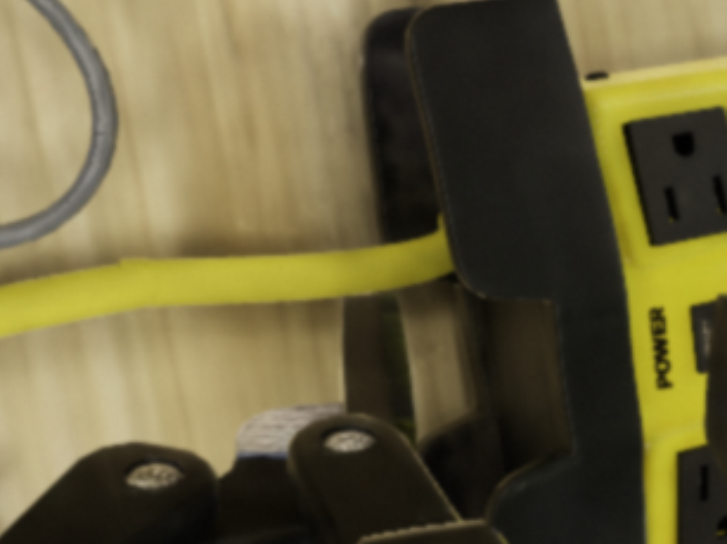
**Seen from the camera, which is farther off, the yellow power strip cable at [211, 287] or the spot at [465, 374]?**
the spot at [465, 374]

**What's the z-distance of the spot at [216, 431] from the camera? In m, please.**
0.292 m

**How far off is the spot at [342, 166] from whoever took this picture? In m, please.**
0.298 m

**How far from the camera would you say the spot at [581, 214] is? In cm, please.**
26.9 cm

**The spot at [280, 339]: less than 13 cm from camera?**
no

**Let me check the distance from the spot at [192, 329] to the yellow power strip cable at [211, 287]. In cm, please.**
2.7 cm

